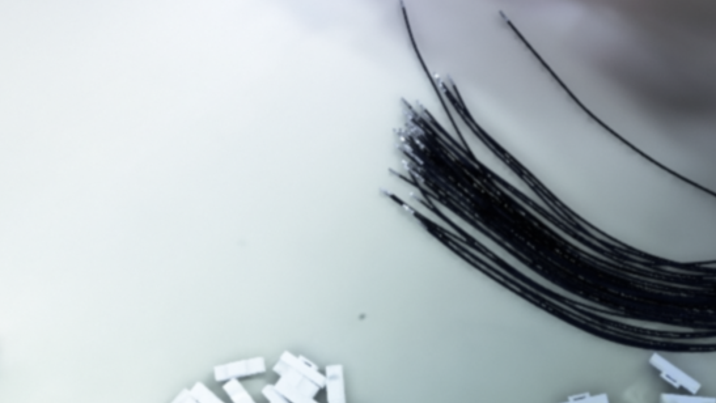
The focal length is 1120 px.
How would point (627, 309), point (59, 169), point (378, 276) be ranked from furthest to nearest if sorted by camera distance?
point (59, 169) → point (378, 276) → point (627, 309)

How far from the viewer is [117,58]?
2.332 ft

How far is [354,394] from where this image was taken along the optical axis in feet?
2.040

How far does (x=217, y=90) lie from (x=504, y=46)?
17.6 centimetres

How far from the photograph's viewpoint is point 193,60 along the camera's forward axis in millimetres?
697

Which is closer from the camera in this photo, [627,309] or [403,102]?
[627,309]

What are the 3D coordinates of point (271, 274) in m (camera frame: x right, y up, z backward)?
(-0.050, -0.042, -0.651)

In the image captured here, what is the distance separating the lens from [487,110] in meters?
0.640

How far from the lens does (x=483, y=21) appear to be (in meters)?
0.653

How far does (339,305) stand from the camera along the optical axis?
63.6 centimetres

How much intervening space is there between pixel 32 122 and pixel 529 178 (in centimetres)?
31.6

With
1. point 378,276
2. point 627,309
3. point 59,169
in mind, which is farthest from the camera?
point 59,169

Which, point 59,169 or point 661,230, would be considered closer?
point 661,230

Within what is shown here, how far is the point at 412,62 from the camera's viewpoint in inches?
25.93

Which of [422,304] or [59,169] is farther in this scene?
[59,169]

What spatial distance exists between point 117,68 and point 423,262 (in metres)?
0.234

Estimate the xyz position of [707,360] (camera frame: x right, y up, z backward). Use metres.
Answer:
(0.182, -0.083, -0.577)

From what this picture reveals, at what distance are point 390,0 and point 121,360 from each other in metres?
0.265

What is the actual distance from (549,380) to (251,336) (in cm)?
17.1

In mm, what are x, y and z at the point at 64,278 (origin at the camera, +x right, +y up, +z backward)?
(-176, -46, -685)

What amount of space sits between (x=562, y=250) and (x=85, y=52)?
326 millimetres

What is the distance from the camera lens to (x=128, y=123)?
69.8 centimetres

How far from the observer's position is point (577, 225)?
60.9cm
